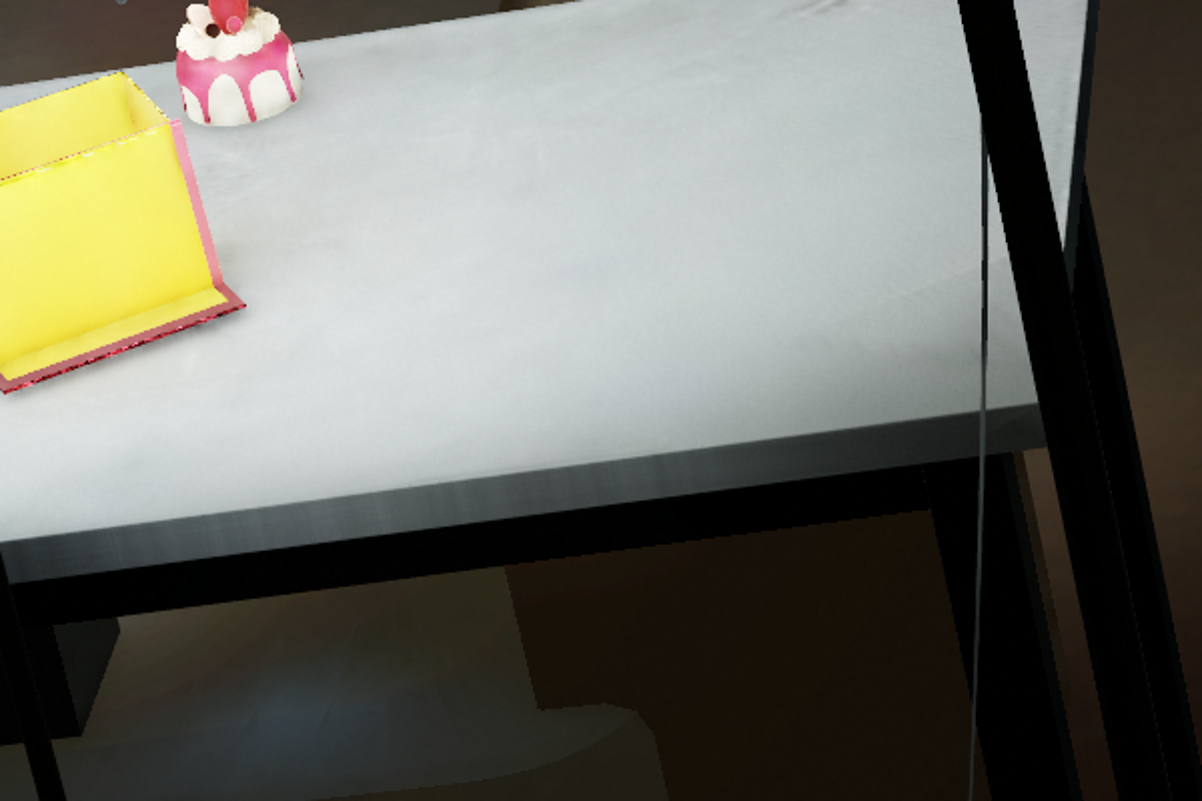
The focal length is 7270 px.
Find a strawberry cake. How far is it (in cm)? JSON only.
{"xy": [213, 69], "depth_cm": 405.3}
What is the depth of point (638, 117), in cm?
394.3
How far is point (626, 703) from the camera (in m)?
4.48
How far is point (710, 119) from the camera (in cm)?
391.8
